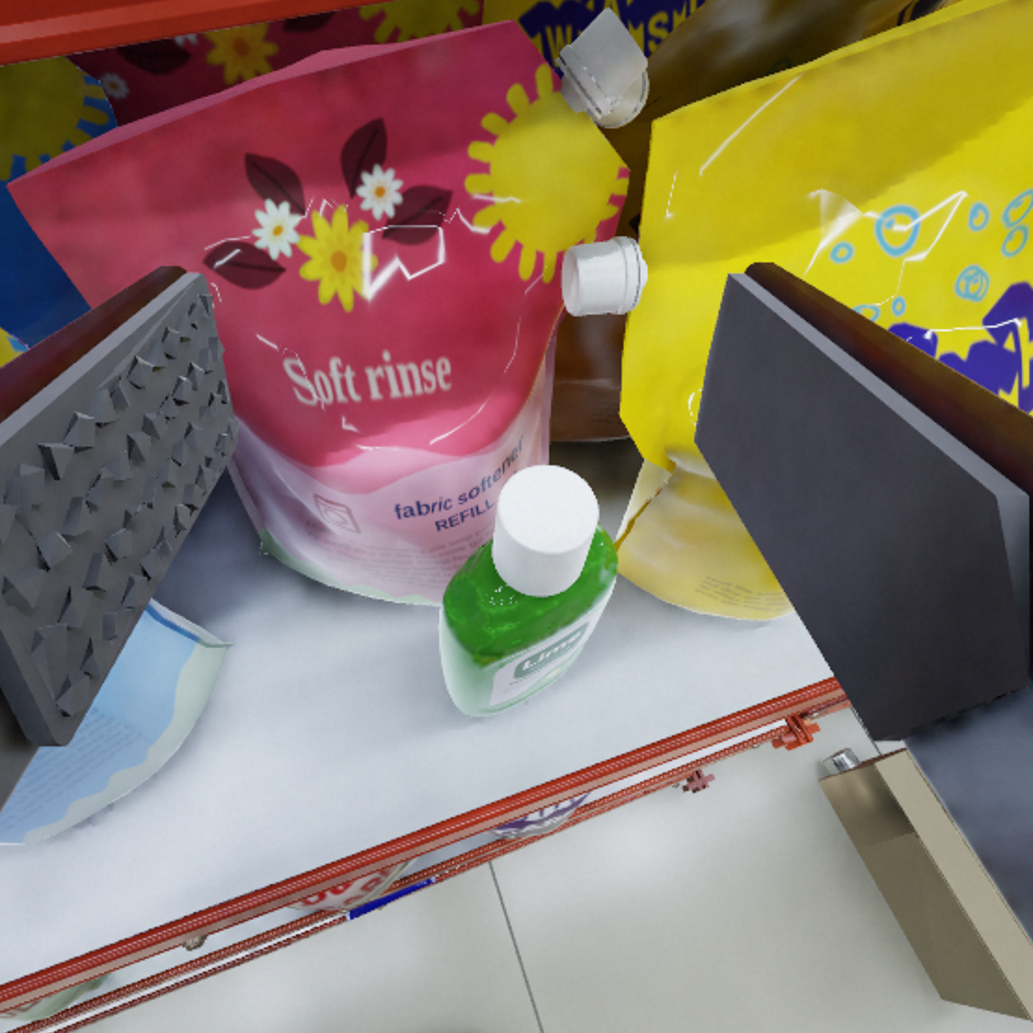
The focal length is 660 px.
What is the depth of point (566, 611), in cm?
22.6
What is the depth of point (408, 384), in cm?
23.2
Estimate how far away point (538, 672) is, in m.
0.28
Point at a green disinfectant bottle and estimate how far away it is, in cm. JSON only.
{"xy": [535, 631], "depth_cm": 22.6}
